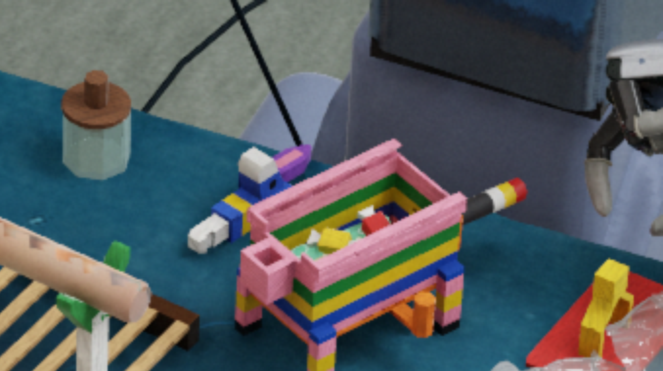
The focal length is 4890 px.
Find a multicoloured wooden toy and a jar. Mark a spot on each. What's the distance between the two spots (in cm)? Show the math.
Multicoloured wooden toy: at (401, 270), depth ≈ 333.4 cm
Jar: at (108, 145), depth ≈ 349.3 cm
Difference in the image plane ≈ 21.9 cm
Depth difference = 349.3 − 333.4 = 15.9 cm
Straight-line distance = √(difference in the image plane² + depth difference²) = √(21.9² + 15.9²) = 27.1 cm
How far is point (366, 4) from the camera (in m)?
4.874
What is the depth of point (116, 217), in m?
3.483
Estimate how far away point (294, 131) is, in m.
4.033
